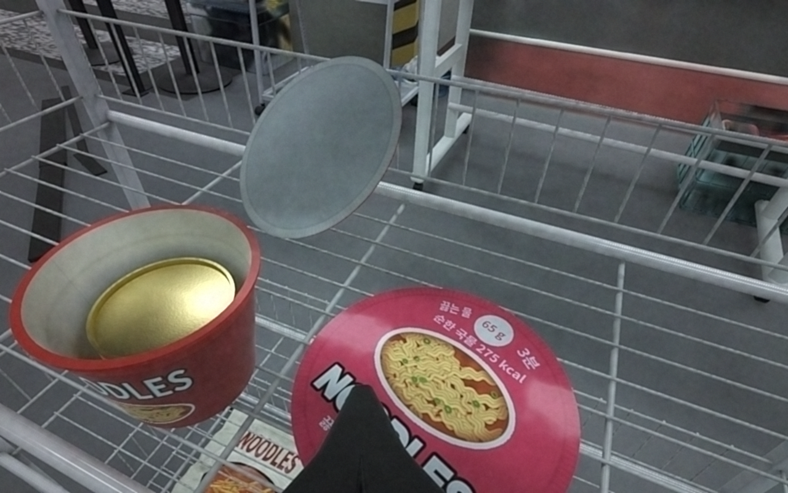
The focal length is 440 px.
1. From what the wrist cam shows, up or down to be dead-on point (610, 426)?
down
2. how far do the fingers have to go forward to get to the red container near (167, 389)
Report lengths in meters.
0.059 m
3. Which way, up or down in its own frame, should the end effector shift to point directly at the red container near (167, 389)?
down
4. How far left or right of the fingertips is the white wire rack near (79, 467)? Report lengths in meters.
left 0.122 m
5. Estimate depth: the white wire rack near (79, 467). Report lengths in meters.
0.187 m
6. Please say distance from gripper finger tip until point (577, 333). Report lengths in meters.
0.185 m
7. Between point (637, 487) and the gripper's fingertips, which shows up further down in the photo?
point (637, 487)
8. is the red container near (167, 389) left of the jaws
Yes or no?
yes
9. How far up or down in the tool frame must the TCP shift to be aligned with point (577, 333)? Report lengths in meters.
down 0.068 m
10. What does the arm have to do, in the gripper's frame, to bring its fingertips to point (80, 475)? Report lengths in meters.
left 0.121 m, down 0.082 m and forward 0.054 m
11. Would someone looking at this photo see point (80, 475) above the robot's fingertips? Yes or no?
no
